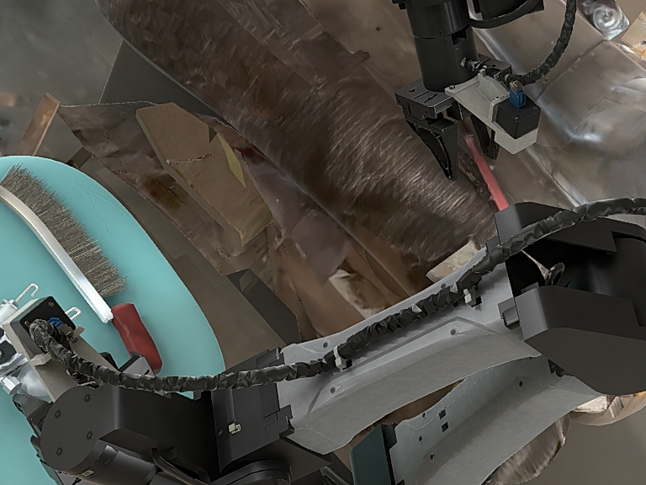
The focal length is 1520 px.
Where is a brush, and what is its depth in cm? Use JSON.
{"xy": [26, 210], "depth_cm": 127.8}
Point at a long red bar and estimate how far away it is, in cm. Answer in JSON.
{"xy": [481, 162], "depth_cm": 152.8}
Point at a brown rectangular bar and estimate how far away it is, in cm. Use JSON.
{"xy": [49, 109], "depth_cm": 158.3}
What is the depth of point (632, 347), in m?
0.913
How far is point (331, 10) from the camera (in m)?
1.577
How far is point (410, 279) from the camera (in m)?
1.547
